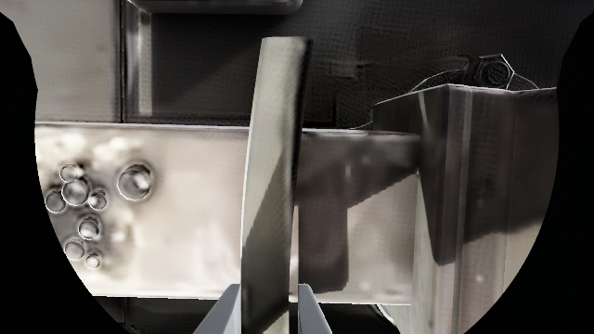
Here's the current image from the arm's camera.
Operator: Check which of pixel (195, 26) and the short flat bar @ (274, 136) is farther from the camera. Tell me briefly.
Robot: Pixel (195, 26), by depth.
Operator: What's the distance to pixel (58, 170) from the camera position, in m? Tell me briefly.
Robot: Approximately 0.153 m.
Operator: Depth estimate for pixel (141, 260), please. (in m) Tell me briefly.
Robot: The camera is 0.157 m from pixel (141, 260).
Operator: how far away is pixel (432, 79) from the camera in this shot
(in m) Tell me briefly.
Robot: It's about 0.233 m away.
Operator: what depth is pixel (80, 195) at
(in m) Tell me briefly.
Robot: About 0.152 m.
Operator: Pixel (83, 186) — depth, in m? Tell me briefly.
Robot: Roughly 0.153 m.
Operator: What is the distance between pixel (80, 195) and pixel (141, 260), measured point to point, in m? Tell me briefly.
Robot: They're about 0.029 m apart.
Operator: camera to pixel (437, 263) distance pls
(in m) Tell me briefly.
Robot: It's roughly 0.136 m from the lens.
